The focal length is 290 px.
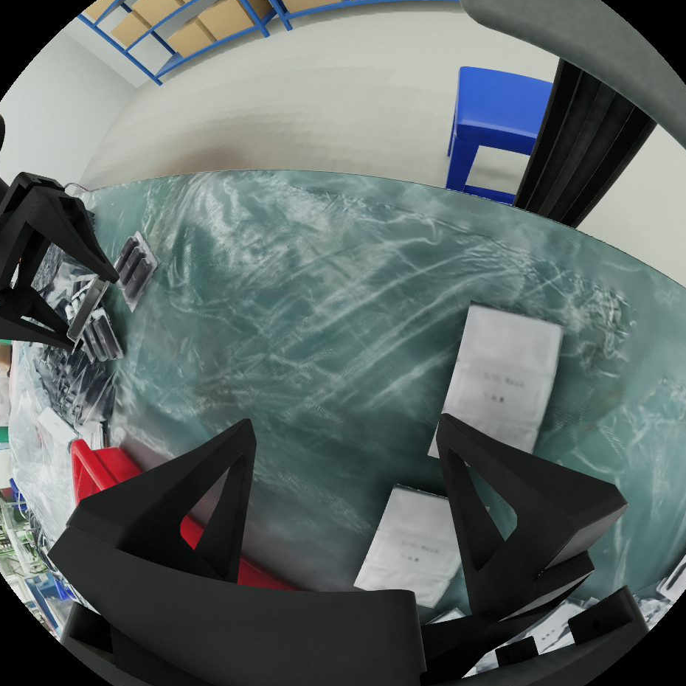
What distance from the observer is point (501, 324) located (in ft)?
0.465

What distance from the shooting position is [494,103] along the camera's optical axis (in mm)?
443

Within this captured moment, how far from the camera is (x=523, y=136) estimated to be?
42.8 centimetres

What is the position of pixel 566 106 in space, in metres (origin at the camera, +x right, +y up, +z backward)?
(0.199, 0.211, -0.140)

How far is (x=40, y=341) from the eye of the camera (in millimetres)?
121

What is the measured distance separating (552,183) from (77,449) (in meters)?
0.612

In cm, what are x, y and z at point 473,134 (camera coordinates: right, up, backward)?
(28.9, 46.5, -48.4)

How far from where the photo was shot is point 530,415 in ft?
0.433

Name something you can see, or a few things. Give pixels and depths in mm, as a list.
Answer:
- blister pack [136, 269]: 248 mm

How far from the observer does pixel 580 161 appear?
0.628 feet

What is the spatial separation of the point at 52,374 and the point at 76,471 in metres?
0.186

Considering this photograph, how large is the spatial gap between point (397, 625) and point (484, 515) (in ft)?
0.242

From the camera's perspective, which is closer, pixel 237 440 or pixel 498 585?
pixel 498 585

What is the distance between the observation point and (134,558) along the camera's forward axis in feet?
0.101

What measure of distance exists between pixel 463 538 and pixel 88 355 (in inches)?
15.76

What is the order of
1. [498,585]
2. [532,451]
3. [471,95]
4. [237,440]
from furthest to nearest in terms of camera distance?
1. [471,95]
2. [532,451]
3. [237,440]
4. [498,585]

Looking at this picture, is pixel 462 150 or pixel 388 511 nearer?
pixel 388 511

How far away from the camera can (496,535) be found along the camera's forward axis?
0.076m
